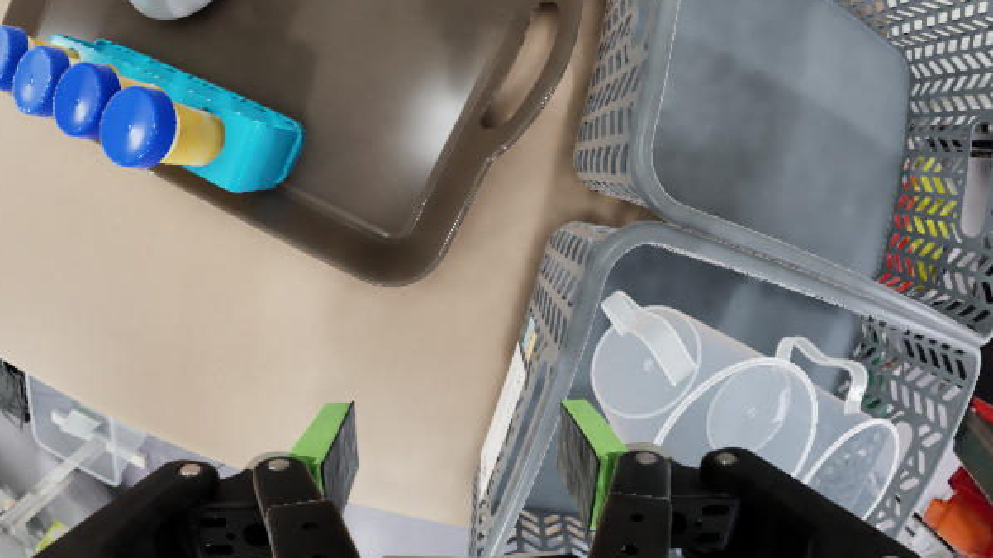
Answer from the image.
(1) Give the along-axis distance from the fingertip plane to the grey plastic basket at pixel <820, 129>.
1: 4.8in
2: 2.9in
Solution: 1: 4.8in
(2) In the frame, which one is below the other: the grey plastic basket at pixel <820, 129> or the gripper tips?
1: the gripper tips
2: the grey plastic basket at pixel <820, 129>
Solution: 1: the gripper tips
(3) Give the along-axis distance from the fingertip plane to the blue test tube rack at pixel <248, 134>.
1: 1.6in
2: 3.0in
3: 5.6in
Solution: 2: 3.0in
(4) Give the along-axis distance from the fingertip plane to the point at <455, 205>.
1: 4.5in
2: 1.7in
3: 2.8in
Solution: 1: 4.5in
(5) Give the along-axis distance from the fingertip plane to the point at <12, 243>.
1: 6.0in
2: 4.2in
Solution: 1: 6.0in
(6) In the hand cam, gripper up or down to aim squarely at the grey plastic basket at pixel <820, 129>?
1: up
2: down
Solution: 1: up
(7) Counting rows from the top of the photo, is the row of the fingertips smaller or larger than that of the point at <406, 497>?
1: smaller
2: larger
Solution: 1: smaller
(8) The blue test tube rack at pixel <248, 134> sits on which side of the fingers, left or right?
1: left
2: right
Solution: 1: left
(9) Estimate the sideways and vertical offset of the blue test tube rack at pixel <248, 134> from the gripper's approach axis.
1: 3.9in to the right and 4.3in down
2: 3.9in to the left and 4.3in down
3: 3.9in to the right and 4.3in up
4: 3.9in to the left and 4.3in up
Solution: 4: 3.9in to the left and 4.3in up
